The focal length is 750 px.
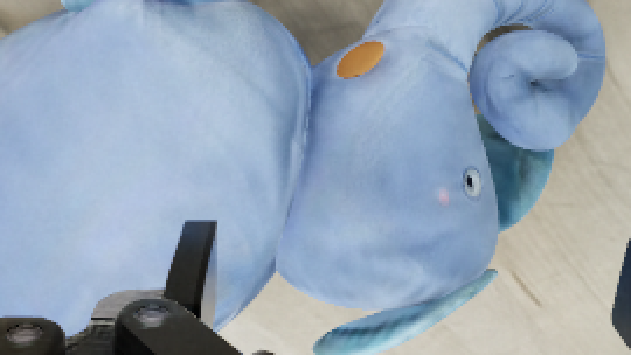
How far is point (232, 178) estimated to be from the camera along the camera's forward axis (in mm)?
214

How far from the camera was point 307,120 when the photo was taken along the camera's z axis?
0.760ft

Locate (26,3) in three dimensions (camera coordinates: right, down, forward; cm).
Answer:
(-11.1, -6.7, 27.8)

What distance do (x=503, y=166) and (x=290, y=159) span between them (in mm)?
106

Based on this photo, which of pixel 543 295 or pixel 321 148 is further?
pixel 543 295

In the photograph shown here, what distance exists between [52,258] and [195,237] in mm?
89

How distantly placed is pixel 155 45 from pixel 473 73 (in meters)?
0.12

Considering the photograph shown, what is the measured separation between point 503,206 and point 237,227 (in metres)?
0.12

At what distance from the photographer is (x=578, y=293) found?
1.398 feet

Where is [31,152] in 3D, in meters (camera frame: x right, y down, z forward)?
(-0.082, -0.007, 0.209)

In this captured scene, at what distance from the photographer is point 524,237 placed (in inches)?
15.40

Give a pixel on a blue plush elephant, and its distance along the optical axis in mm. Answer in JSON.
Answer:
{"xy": [340, 197], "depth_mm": 227}

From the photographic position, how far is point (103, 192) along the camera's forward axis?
20.7cm

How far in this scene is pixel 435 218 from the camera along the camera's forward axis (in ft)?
0.76

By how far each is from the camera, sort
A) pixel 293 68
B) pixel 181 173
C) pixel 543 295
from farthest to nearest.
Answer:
pixel 543 295 → pixel 293 68 → pixel 181 173

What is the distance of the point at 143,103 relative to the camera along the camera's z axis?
20.5 centimetres

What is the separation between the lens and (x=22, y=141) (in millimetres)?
210
